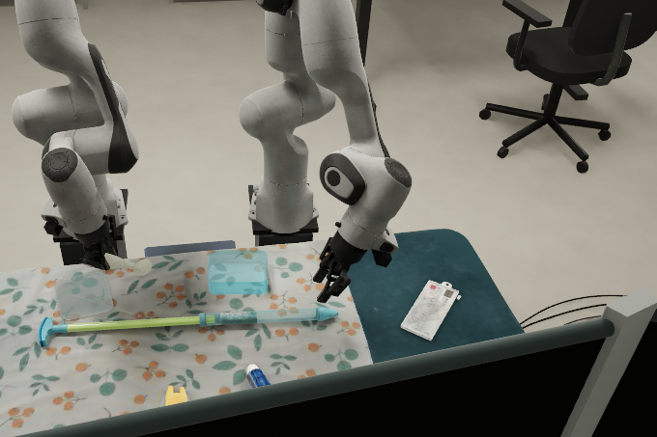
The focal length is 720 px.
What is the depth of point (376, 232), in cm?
142.3
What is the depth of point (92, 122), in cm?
161.9
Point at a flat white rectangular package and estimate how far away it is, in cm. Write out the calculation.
Pixel: (421, 325)
Edges: (416, 299), (444, 317)
Apparent size = √((444 − 416)² + (317 − 299)²) = 33 px
Actual size ≈ 7.7 cm
Distance from the camera = focal length × actual size ÷ apparent size = 720 × 7.7 ÷ 33 = 168.0 cm
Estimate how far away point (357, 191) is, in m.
1.39
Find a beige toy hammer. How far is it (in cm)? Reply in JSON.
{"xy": [146, 268], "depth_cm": 159.0}
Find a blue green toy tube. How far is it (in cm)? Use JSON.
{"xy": [306, 314], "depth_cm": 159.5}
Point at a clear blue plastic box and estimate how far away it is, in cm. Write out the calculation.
Pixel: (238, 275)
Edges: (207, 272), (267, 272)
Apparent size = 267 − 207 = 60 px
Actual size ≈ 14.4 cm
Distance from the camera = focal length × actual size ÷ apparent size = 720 × 14.4 ÷ 60 = 172.8 cm
